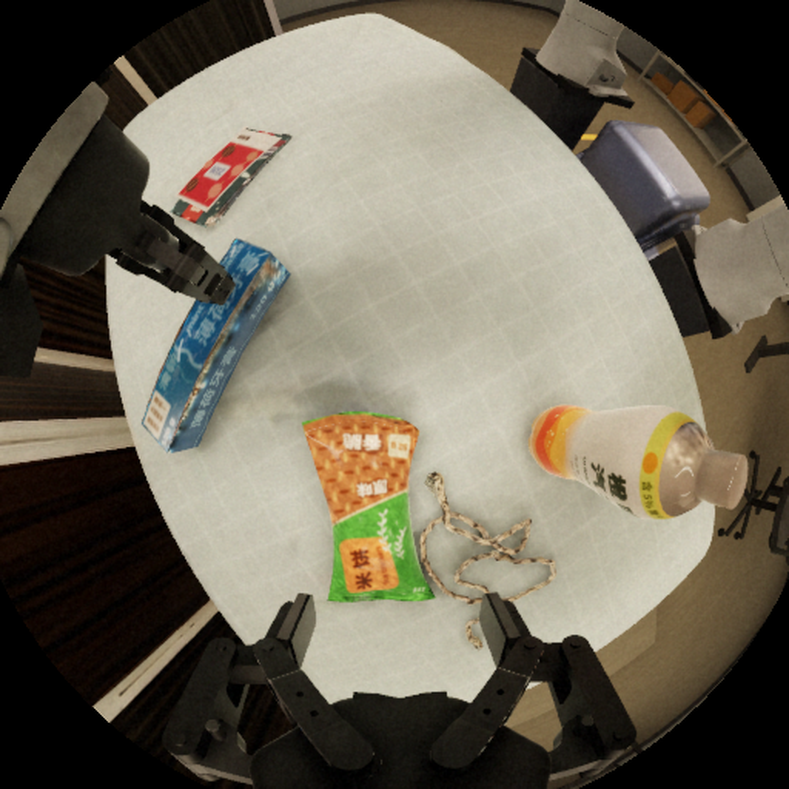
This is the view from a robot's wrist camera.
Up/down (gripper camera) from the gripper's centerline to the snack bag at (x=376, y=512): Up
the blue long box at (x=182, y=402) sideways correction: Left by 19.2cm
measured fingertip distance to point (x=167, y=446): 24.2cm
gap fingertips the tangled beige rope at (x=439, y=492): 14.0cm
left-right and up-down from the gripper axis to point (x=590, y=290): Right by 21.7cm / up by 22.4cm
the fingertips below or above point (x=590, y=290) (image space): Below
